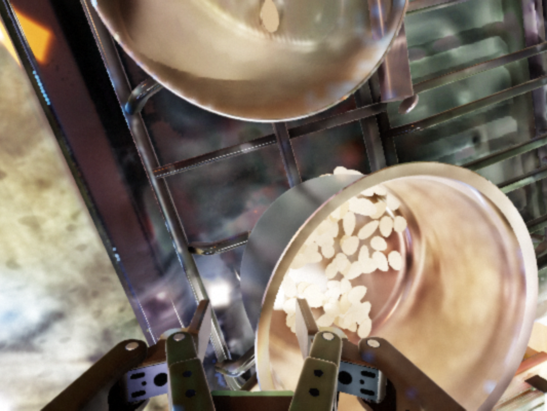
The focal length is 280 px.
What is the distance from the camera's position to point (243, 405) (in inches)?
3.63

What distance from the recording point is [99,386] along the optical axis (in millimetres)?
94

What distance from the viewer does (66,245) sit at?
24.2 cm

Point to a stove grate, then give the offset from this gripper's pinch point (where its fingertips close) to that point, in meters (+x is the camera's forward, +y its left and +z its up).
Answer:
(106,43), offset (0.035, 0.116, 0.190)

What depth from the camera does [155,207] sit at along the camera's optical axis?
26.2 cm

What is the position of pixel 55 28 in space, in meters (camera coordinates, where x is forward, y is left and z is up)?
(0.213, 0.173, 0.140)

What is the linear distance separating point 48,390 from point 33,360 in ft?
0.11

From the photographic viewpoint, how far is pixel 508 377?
0.20 metres

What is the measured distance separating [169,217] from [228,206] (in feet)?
0.22

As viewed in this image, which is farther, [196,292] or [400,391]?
[196,292]

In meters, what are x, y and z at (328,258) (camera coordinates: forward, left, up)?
(0.258, -0.049, -0.047)

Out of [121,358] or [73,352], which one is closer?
[121,358]

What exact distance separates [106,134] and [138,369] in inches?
7.77

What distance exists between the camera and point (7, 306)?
0.23 m

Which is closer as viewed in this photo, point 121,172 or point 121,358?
point 121,358

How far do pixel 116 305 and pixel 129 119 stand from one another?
173 millimetres

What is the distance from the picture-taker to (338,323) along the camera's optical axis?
267 mm

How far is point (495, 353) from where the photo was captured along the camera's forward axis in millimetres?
203
